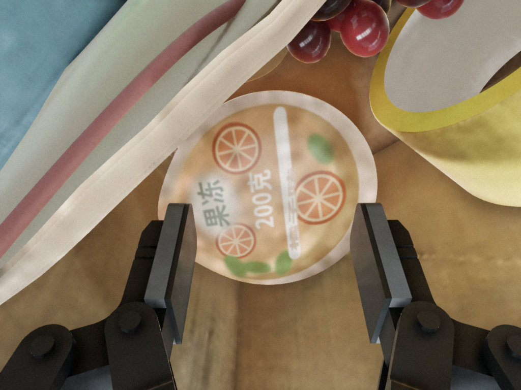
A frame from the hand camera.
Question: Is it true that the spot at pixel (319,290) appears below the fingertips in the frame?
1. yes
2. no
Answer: 1

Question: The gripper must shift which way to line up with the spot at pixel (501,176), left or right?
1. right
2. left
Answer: 1

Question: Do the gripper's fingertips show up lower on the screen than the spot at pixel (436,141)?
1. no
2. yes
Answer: 2

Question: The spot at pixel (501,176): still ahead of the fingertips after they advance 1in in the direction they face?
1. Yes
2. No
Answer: 2

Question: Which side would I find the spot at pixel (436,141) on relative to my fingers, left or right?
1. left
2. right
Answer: 2

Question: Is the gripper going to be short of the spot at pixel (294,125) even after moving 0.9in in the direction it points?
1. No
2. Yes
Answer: 2

